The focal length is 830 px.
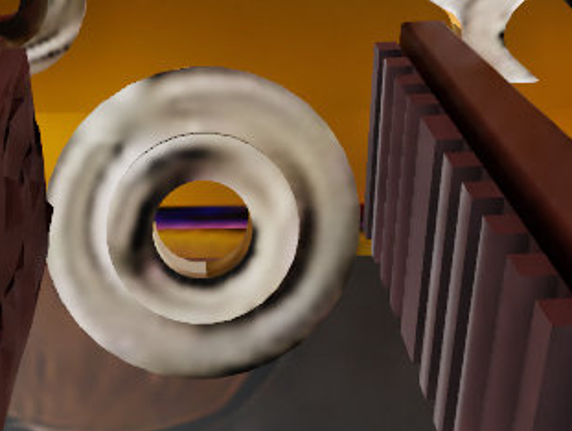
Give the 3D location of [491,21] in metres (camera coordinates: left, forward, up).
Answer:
(-0.035, 0.144, 0.034)

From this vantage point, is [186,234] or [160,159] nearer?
[160,159]

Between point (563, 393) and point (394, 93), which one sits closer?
point (563, 393)

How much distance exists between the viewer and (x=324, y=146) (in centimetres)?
8.4

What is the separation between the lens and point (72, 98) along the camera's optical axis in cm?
14.6

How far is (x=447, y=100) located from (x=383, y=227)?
0.017m

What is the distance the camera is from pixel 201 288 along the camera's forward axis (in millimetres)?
83

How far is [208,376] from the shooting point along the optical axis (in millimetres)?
87

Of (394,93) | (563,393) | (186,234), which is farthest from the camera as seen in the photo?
(186,234)

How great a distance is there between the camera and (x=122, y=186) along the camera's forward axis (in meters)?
0.080

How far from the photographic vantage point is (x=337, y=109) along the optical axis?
0.503ft

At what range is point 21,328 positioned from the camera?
67 millimetres

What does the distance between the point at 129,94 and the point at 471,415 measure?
4.4 cm

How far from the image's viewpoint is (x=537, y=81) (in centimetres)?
15.5

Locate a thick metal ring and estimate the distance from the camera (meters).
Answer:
(276, 277), 0.083 meters

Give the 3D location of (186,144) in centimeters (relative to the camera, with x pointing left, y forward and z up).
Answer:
(1.0, 8.0, 0.7)
